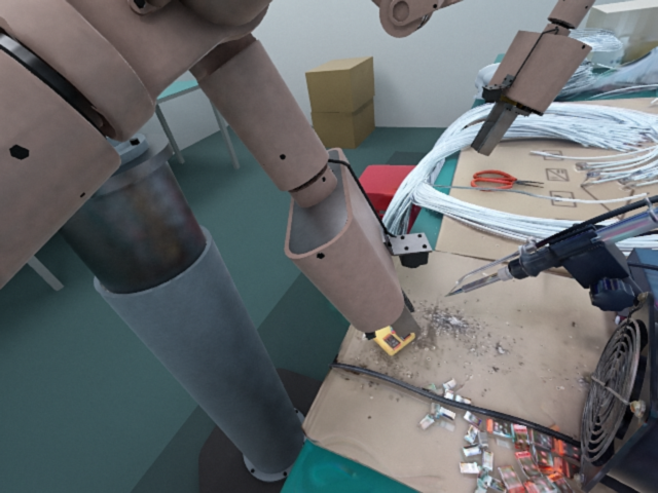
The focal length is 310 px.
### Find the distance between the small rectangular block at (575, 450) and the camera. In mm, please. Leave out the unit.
260

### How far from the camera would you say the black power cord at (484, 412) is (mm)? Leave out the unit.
289

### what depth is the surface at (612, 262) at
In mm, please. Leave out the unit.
233

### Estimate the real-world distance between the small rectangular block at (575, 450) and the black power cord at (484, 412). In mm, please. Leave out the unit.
71

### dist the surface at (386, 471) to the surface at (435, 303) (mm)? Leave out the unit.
202

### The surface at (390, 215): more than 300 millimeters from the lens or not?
yes

